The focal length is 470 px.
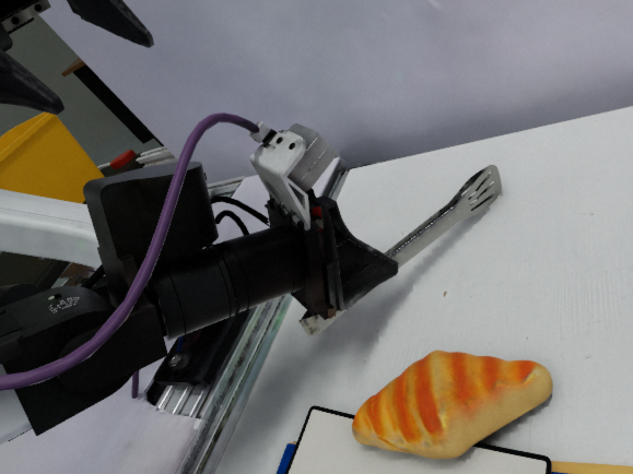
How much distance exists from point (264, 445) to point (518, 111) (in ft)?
1.683

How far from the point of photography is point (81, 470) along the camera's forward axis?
1.994ft

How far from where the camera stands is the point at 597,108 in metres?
0.547

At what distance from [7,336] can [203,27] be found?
54.5 cm

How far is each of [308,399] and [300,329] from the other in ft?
0.303

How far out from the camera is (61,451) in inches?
25.69

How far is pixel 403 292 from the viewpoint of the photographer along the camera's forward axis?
0.502 m

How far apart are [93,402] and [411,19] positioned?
515 millimetres

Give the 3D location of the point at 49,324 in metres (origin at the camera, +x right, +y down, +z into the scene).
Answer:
(-0.141, 0.046, 0.305)

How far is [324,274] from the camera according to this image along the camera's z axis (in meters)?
0.399

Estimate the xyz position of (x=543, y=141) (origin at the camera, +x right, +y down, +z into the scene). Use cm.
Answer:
(29.1, -12.3, 52.8)

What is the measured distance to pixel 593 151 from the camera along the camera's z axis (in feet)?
1.547

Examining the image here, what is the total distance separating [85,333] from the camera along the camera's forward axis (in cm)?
30.9

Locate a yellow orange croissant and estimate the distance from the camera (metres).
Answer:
(429, 425), 0.330 metres

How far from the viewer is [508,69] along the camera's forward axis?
1.830ft
